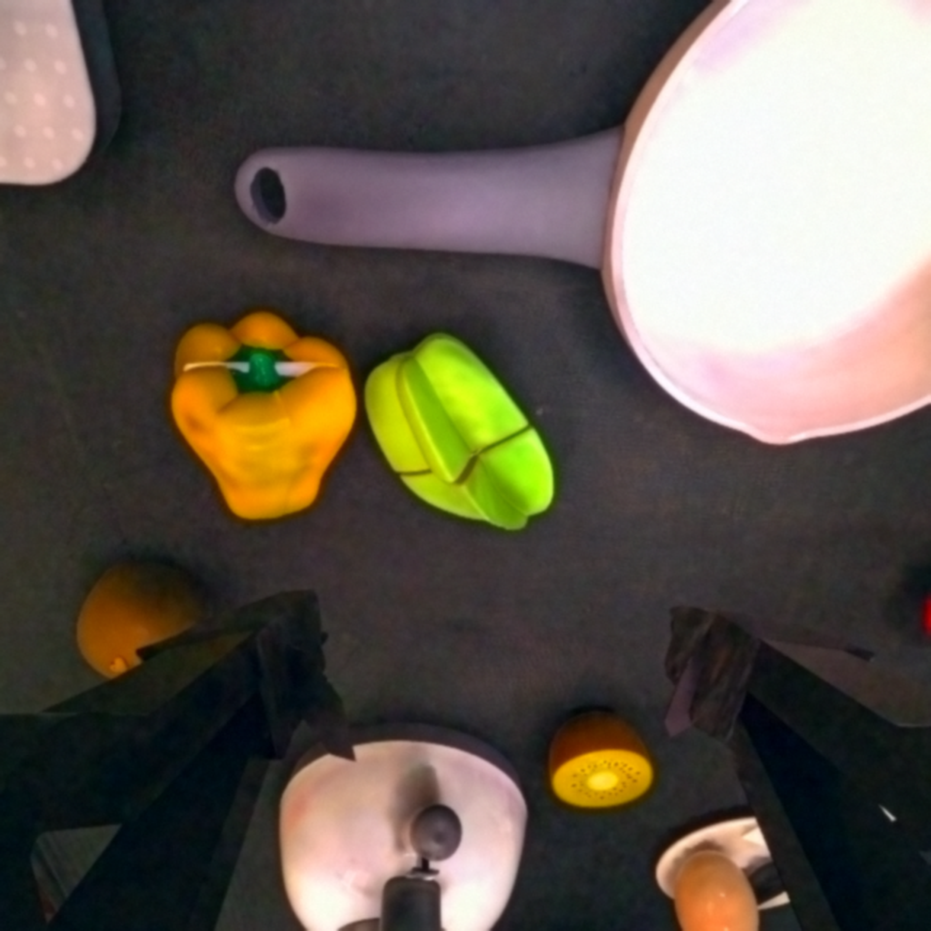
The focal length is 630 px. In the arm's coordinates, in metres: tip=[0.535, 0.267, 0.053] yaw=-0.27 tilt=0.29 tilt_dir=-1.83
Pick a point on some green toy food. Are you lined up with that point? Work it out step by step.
Green toy food: at (444, 394)
Spot straight below the gripper: (481, 436)
Gap right in the image ~ -0.011 m
Gap up in the image ~ 0.017 m
Image right, in the arm's axes = (cos(yaw), sin(yaw)) = (cos(-0.27), sin(-0.27)) = (0.964, -0.267)
Image up, in the arm's axes = (-sin(yaw), cos(yaw)) = (0.267, 0.964)
Move = gap right * image right + gap up * image up = -0.011 * (0.964, -0.267) + 0.017 * (0.267, 0.964) = (-0.006, 0.019) m
Goal = tip + move = (0.535, 0.267) + (-0.006, 0.019) = (0.529, 0.286) m
Length of the move = sqrt((-0.006)**2 + 0.019**2) = 0.01992 m
Lined up (within 0.02 m)? 0.01992 < 0.02, so yes
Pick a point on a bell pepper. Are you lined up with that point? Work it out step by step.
Bell pepper: at (236, 435)
Spot straight below the gripper: (481, 436)
Gap right in the image ~ -0.064 m
Gap up in the image ~ 0.017 m
Image right, in the arm's axes = (cos(yaw), sin(yaw)) = (cos(-0.27), sin(-0.27)) = (0.964, -0.267)
Image up, in the arm's axes = (-sin(yaw), cos(yaw)) = (0.267, 0.964)
Move = gap right * image right + gap up * image up = -0.064 * (0.964, -0.267) + 0.017 * (0.267, 0.964) = (-0.057, 0.033) m
Goal = tip + move = (0.535, 0.267) + (-0.057, 0.033) = (0.478, 0.300) m
Length of the move = sqrt((-0.057)**2 + 0.033**2) = 0.066 m
Lined up (within 0.02 m)? 0.066 >= 0.02, so no
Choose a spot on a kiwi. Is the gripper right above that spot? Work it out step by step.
Kiwi: at (614, 752)
Spot straight below the gripper: (481, 436)
Gap right in the image ~ 0.059 m
Gap up in the image ~ -0.154 m
Image right, in the arm's axes = (cos(yaw), sin(yaw)) = (cos(-0.27), sin(-0.27)) = (0.964, -0.267)
Image up, in the arm's axes = (-sin(yaw), cos(yaw)) = (0.267, 0.964)
Move = gap right * image right + gap up * image up = 0.059 * (0.964, -0.267) + (-0.154) * (0.267, 0.964) = (0.016, -0.164) m
Goal = tip + move = (0.535, 0.267) + (0.016, -0.164) = (0.551, 0.103) m
Length of the move = sqrt(0.016**2 + (-0.164)**2) = 0.165 m
Lined up (within 0.02 m)? 0.165 >= 0.02, so no
